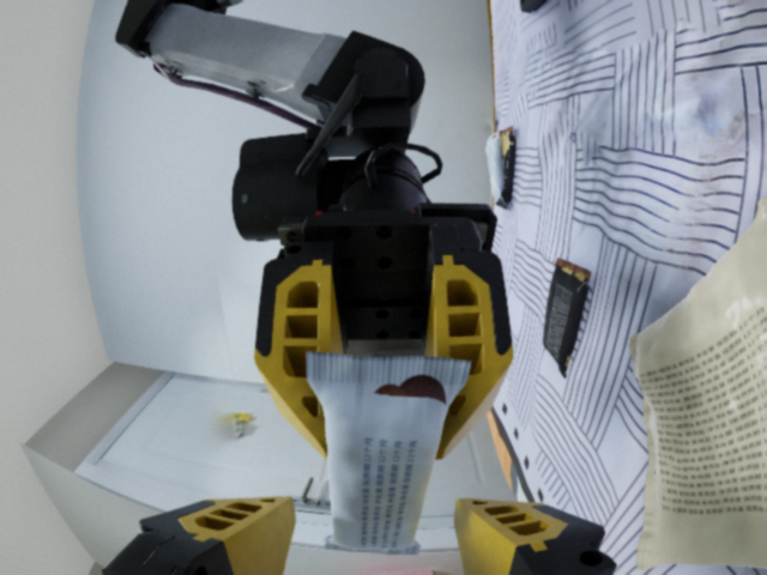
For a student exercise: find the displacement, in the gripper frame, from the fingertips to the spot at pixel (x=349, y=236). Left 0.010 meters / up 0.113 meters / forward 0.018 meters.
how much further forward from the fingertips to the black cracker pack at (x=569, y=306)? 0.164 meters.
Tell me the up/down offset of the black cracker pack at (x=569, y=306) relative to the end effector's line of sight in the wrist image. Up 0.076 meters.
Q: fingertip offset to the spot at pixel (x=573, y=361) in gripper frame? Right 0.187 meters / up 0.021 meters / forward 0.172 meters.
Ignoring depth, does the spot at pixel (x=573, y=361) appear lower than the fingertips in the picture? No.
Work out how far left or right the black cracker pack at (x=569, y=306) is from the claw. Right 0.175 meters.
